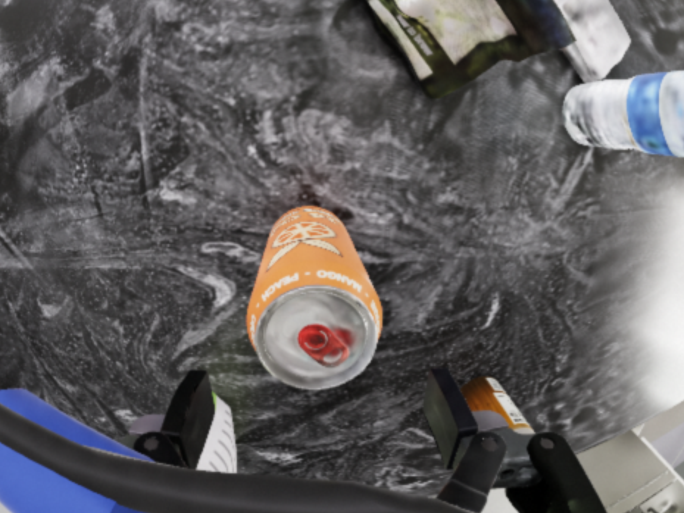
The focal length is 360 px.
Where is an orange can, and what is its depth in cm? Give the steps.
Position in the image: (314, 307)
Endpoints: (256, 282), (382, 319)
Span in the image = √((382 - 256)² + (319 - 282)²) = 131 px
True span ≈ 6.1 cm
Distance = focal length · true span / span in the image = 360 · 6.1 / 131 = 16.8 cm
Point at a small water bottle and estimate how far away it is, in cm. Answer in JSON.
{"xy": [658, 125], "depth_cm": 16.5}
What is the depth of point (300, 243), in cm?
19.0
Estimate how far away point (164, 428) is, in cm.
9.7
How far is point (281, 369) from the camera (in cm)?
16.4
